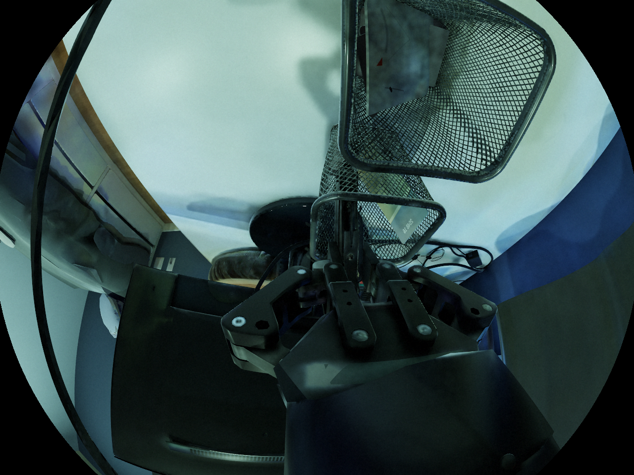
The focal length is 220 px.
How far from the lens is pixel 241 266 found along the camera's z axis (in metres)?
0.414

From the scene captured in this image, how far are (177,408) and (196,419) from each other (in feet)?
0.093

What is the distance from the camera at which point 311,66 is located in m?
0.147

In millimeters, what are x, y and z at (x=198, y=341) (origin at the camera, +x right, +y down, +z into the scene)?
(-151, 134, 236)

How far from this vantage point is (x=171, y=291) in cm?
26.7

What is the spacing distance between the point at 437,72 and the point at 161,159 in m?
0.319

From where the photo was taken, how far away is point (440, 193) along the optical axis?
27.4 cm

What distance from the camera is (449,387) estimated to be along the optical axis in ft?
0.101

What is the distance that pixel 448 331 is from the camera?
3.04 inches

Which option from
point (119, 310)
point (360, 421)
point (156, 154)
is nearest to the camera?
point (360, 421)

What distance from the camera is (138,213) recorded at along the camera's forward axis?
4.518 feet

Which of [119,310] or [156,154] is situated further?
[119,310]

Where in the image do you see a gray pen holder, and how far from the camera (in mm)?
[349, 23], 49 mm

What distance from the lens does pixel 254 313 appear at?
0.085m

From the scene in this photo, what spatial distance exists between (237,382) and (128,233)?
1702 millimetres

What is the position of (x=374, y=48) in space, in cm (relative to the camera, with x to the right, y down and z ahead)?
(2.9, -9.5, 8.0)

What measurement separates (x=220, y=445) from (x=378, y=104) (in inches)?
14.86

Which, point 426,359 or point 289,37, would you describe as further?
point 289,37
